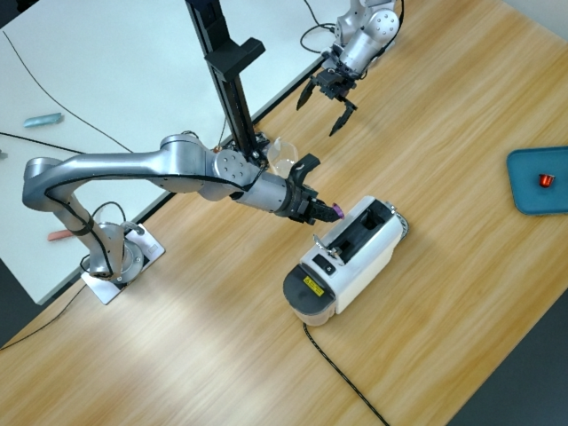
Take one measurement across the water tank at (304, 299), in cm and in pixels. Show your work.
Actual span: about 7.6 cm
Edge pixels: (293, 310), (321, 283)
Span in the image = sqrt((321 - 293)^2 + (310 - 283)^2) = 39 px
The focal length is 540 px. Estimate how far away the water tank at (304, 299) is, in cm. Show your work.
Distance from the camera = focal length * actual span / span in the image = 540 * 7.6 / 39 = 105.2 cm
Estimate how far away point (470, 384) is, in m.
1.123
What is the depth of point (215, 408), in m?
1.149
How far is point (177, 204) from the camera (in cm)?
132.9
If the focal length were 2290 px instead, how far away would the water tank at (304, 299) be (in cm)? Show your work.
Distance from the camera = focal length * actual span / span in the image = 2290 * 7.6 / 39 = 446.3 cm
